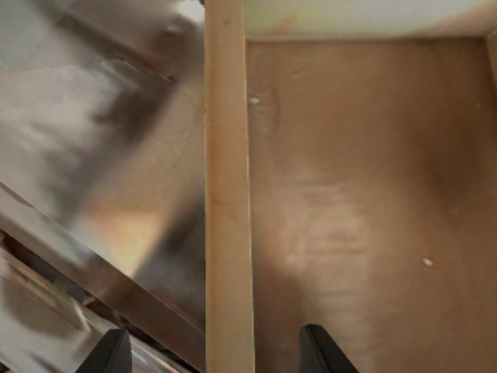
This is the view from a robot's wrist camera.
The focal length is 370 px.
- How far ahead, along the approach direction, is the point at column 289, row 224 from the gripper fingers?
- I'd say 5.7 cm.
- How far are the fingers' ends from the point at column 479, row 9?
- Around 17.2 cm to the point at column 479, row 9.
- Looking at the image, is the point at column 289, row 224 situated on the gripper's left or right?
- The point at column 289, row 224? right.
